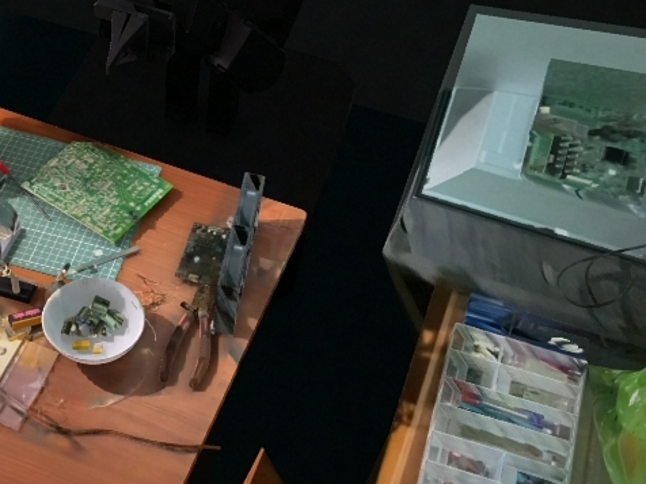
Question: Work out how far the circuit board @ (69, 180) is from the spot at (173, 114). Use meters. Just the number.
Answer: 0.86

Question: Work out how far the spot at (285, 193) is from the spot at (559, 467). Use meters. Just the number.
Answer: 0.93

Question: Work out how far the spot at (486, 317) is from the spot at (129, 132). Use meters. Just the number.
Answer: 0.99

